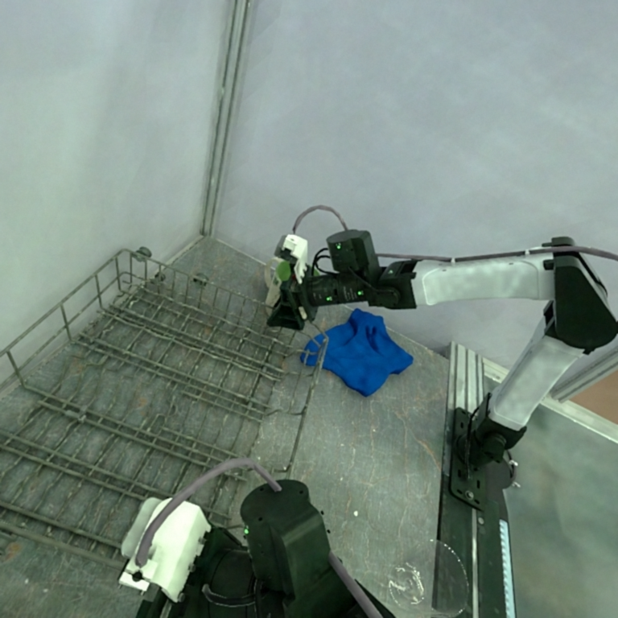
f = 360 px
[INFO] depth at the clear cup at (428, 578): 53.1 cm
[INFO] excess range of the blue cloth at (364, 359) relative to the grey wire dish rack at (7, 533): 43.2 cm
[INFO] distance camera to the point at (298, 250): 59.9 cm
[INFO] camera distance difference the point at (48, 380) vs the point at (65, 478): 8.0 cm
[INFO] distance camera to the point at (598, 370): 84.5 cm
